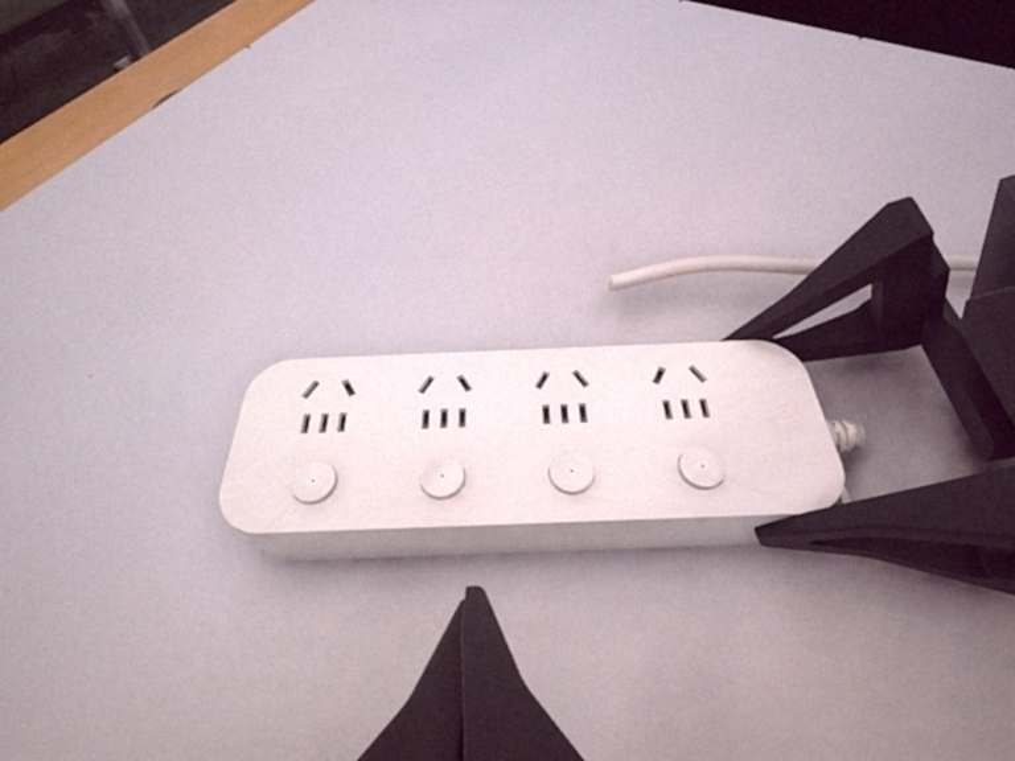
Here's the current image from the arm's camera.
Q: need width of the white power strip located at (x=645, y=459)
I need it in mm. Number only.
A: 72
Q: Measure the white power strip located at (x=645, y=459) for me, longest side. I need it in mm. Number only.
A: 221
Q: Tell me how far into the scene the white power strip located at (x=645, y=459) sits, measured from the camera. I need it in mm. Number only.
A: 187
